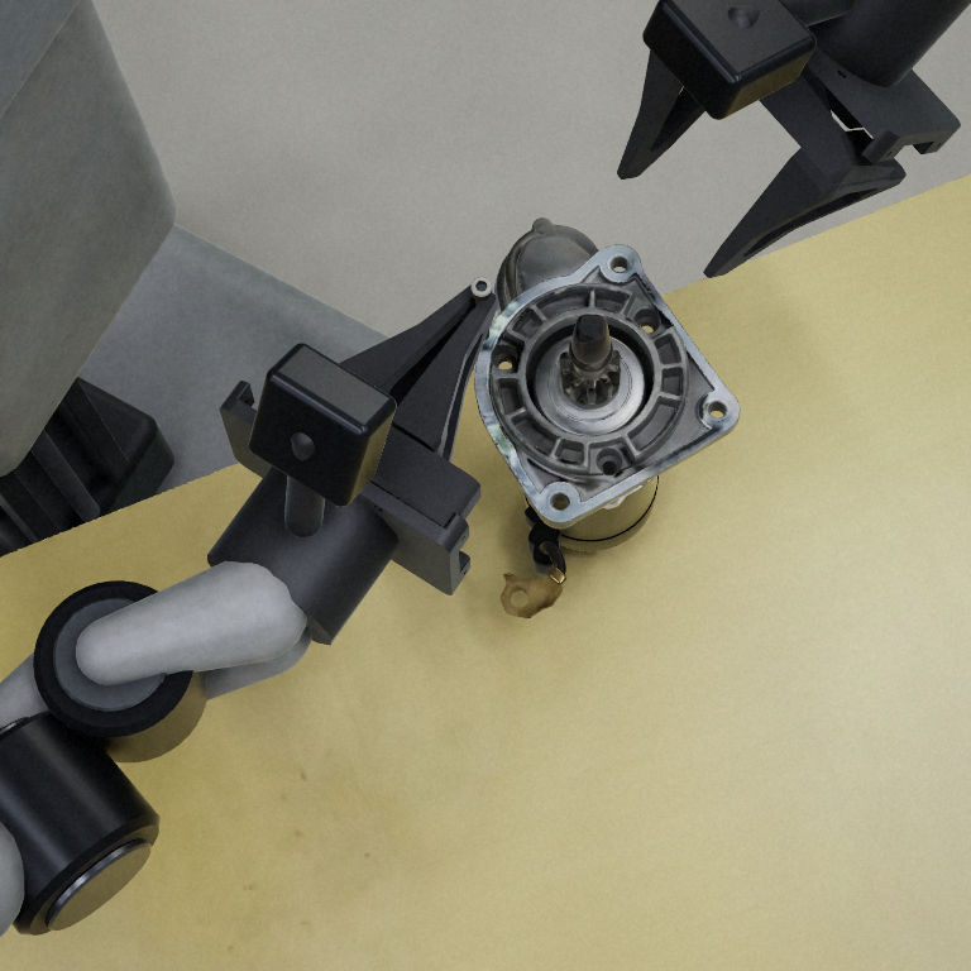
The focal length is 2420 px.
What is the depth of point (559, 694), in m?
1.124
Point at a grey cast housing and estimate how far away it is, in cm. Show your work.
Pixel: (564, 280)
Edge pixels: (482, 420), (667, 304)
Apparent size = √((667 − 482)² + (420 − 304)²) = 218 px
Real size ≈ 9.1 cm
Distance from the camera = focal length × real size / apparent size = 2420 × 9.1 / 218 = 101.0 cm
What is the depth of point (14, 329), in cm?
102.2
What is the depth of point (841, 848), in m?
1.098
